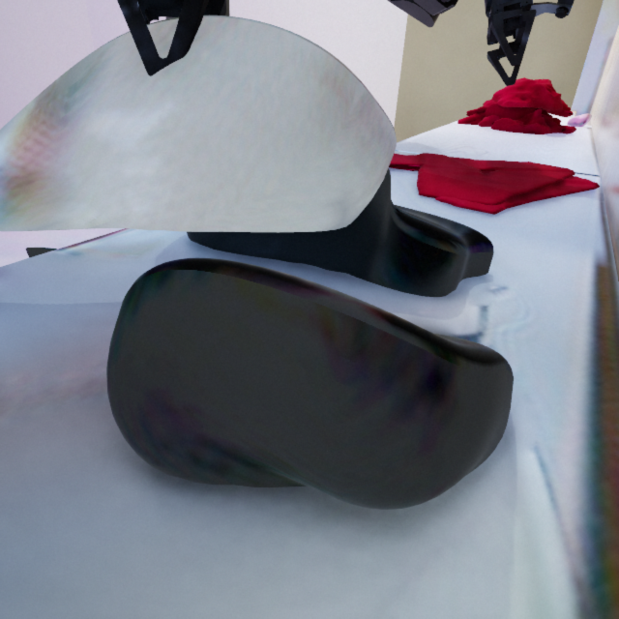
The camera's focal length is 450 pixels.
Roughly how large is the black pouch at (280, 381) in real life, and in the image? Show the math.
Actual size: about 15.5 cm
Edge pixels: (108, 355), (508, 416)
Size in the image = sqrt((508 - 108)^2 + (416 - 355)^2) = 405 px
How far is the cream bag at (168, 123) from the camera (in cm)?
28.1
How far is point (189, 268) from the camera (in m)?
0.17
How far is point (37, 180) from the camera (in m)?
0.27
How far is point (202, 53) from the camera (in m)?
0.26
